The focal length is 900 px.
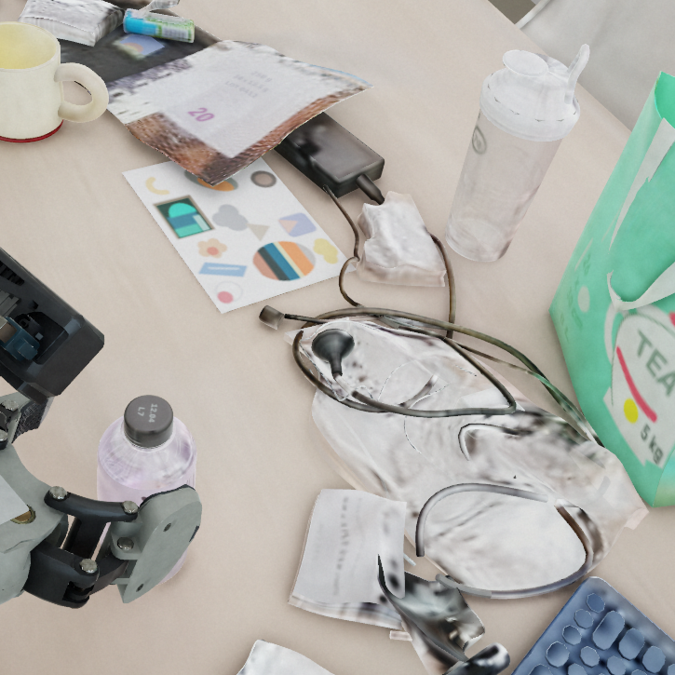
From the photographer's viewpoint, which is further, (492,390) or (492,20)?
(492,20)

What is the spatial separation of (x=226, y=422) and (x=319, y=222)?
28.4 cm

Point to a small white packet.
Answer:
[368,525]

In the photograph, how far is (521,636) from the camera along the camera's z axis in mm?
681

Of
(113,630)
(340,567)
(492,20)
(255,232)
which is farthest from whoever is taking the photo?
(492,20)

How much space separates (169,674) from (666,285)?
470 millimetres

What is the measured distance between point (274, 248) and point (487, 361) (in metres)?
0.243

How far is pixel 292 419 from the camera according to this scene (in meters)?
0.777

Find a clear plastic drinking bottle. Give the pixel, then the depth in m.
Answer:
[503,199], 0.885 m

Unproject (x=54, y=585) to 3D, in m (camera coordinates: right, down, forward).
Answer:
(-0.122, 0.107, 0.386)

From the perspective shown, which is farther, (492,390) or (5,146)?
(5,146)

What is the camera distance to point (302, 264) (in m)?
0.903

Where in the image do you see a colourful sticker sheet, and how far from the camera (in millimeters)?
(261, 219), 938 millimeters

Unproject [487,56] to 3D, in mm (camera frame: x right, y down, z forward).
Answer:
(208, -390, 1247)

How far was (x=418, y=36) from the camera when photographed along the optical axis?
4.099 feet

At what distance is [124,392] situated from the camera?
76.5 cm

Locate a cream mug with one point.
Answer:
(9, 60)

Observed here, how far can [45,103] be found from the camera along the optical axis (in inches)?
36.74

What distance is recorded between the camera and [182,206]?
930 millimetres

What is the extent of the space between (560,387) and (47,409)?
0.524 meters

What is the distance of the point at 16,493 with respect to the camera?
0.396 meters
